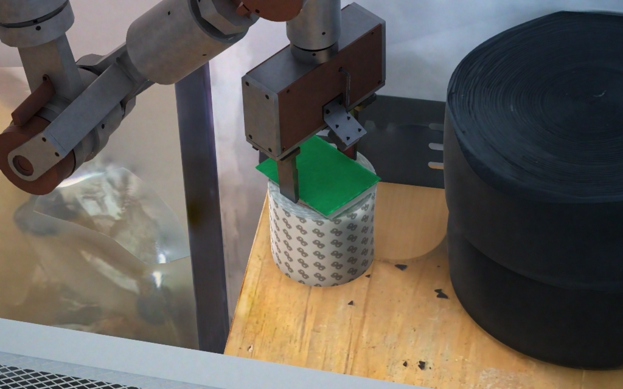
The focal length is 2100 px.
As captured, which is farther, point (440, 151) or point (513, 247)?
point (440, 151)

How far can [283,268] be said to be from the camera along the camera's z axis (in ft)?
7.055

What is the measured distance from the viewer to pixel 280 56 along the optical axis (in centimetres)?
198.5

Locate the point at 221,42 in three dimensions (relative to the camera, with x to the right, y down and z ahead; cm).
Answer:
(-8.3, -14.1, 194.0)

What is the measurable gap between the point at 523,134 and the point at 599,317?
0.628ft

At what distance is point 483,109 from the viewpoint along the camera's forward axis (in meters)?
1.991

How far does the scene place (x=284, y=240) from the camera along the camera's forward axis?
6.944 feet

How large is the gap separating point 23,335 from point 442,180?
1.236 metres

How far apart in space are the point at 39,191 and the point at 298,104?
0.267 meters

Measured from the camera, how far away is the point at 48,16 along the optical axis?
6.591ft

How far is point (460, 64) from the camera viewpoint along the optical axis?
6.683ft

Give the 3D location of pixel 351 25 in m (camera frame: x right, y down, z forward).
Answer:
(0.038, -0.162, 2.015)

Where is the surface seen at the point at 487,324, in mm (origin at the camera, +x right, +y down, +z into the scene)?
(174, 128, 2076)

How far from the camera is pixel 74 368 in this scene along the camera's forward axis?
3.350ft

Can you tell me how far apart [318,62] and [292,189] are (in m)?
0.155

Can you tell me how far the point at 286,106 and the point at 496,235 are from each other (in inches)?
9.16

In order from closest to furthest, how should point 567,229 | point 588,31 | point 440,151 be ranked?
point 567,229 < point 588,31 < point 440,151

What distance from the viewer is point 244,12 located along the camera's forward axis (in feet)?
6.107

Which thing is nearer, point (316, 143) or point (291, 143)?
point (291, 143)

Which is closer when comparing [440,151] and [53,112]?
[53,112]

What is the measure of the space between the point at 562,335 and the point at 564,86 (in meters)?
0.239

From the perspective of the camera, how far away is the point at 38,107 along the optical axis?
2.012 meters

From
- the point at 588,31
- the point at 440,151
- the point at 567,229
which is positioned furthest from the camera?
the point at 440,151
